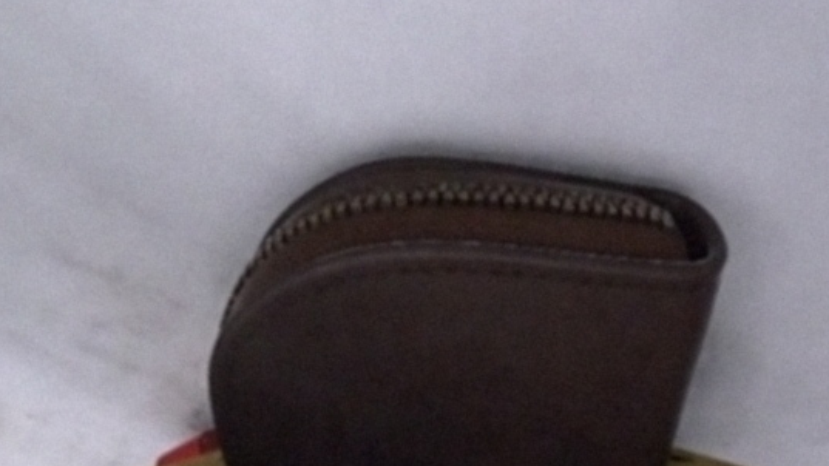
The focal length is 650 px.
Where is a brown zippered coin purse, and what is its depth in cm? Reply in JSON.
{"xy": [539, 374], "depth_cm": 10.6}
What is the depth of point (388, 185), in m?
0.105
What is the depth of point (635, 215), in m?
0.104
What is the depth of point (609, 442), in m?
0.117
